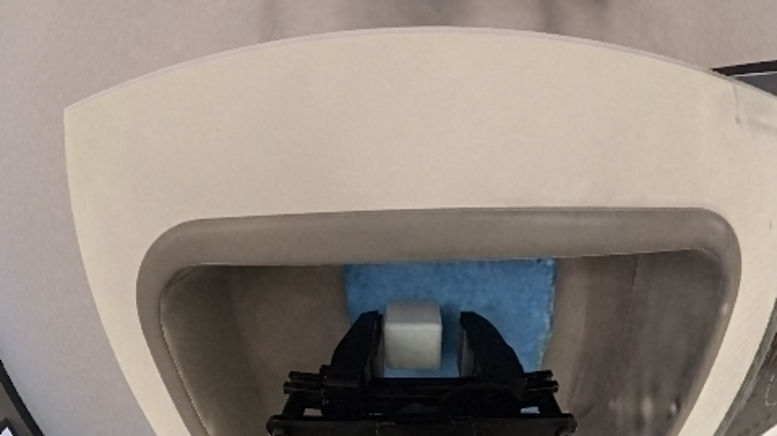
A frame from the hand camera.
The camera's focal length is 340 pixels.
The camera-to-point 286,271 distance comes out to 16 centimeters.
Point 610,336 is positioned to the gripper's right.
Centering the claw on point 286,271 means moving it 7 centimeters to the left and 2 centimeters up.
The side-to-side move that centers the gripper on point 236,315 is 10 centimeters to the left.
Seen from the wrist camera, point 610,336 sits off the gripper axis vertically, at 2 centimeters down.
